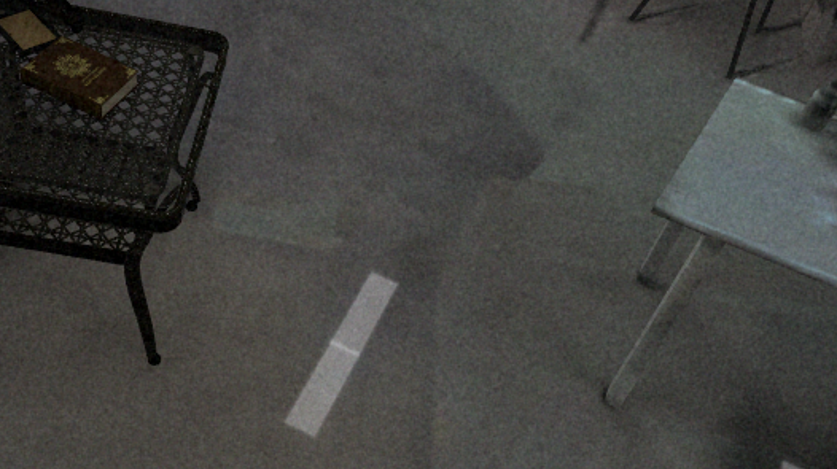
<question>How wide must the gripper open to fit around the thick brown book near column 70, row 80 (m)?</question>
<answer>0.22 metres.</answer>
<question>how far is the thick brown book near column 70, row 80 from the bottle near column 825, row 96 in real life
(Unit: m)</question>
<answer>1.81 metres.</answer>
